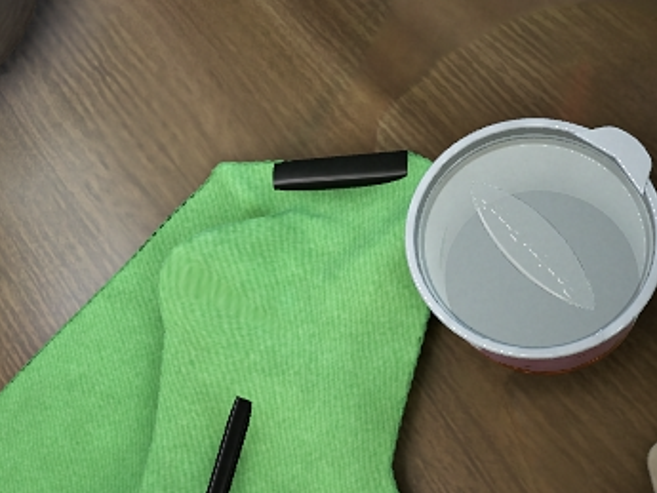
- does the surface at <429, 115> sit closer to the lens than the surface at <2, 147> does
A: Yes
B: No
- A
- What's the straight distance from the surface at <23, 235> over to the surface at <94, 103>?
A: 6 centimeters
B: 3 centimeters
- A
- So how far is the surface at <237, 453> from the surface at <429, 115>?
A: 25 centimeters
B: 14 centimeters
C: 7 centimeters
- B
- Figure out whether the surface at <94, 103> or the surface at <431, 414> is nearer the camera.
A: the surface at <431, 414>
B: the surface at <94, 103>
- A
- Find the depth of the surface at <23, 235>.
A: 73 centimeters
B: 15 centimeters
C: 7 centimeters
D: 34 centimeters
- D
- Depth reading at the surface at <179, 273>?
A: 71 centimeters
B: 17 centimeters
C: 28 centimeters
D: 44 centimeters
- C
- The surface at <237, 453> is how far from the camera?
A: 16 centimeters
B: 27 centimeters
- B
